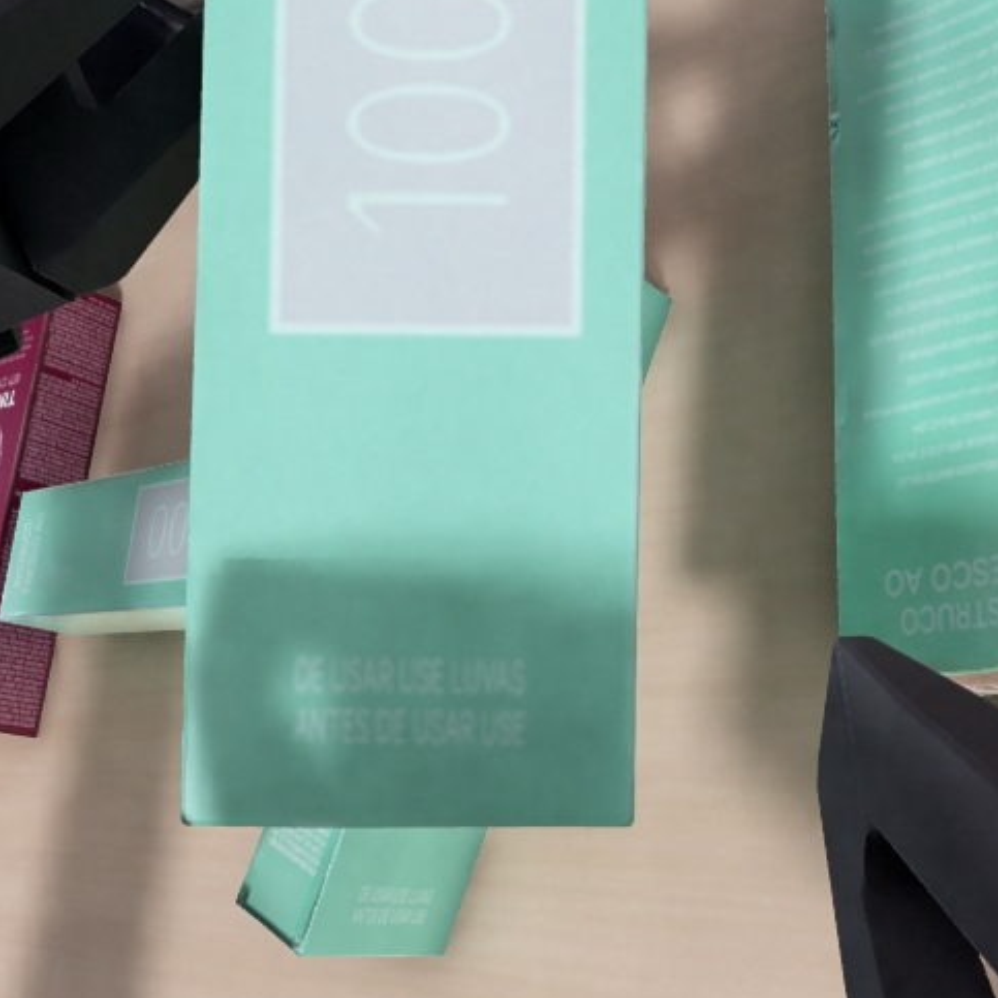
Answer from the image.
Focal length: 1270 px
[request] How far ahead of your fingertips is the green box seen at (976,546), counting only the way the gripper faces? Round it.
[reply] Roughly 0.12 m ahead of the tips.
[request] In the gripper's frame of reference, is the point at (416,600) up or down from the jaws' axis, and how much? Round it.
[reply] The TCP, moving up or down in the end effector's frame to center on the point at (416,600), needs to go 0.01 m down.
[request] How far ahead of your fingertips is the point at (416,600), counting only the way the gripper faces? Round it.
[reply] Roughly 0.03 m ahead of the tips.
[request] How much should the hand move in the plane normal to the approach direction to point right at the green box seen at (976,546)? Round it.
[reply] The gripper should go 0.09 m to the right and 0.05 m down.
